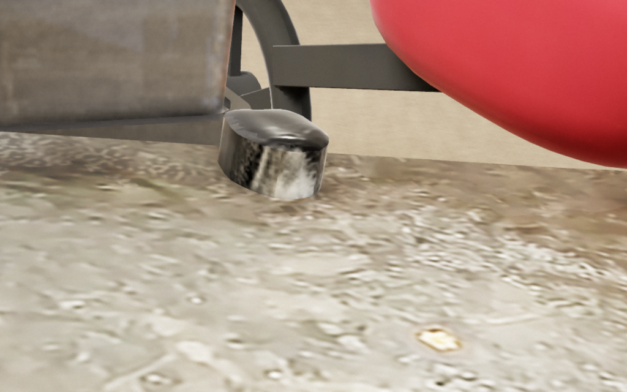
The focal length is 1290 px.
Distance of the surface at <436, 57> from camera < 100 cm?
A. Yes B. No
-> B
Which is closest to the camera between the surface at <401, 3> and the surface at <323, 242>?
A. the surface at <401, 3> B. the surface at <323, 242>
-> B
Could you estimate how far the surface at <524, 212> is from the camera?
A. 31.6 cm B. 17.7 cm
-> A
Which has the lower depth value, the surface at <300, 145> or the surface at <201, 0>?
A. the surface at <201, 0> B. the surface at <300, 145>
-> B
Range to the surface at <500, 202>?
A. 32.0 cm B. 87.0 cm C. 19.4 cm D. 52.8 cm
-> A
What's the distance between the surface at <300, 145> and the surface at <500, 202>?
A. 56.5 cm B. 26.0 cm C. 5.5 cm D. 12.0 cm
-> C
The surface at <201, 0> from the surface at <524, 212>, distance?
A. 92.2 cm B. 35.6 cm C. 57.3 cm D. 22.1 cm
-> D
